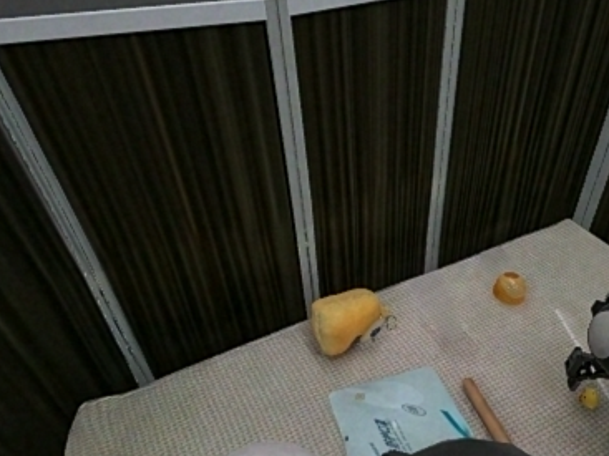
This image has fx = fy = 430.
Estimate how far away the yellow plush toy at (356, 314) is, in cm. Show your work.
True span ~ 16.6 cm
Edges: (313, 332), (381, 305)
Apparent span = sqrt((381 - 313)**2 + (332 - 305)**2) = 73 px
Depth = focal length * true span / apparent span = 430 * 16.6 / 73 = 97.8 cm
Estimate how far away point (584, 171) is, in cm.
148.0
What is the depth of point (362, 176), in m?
0.996
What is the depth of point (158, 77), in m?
0.718
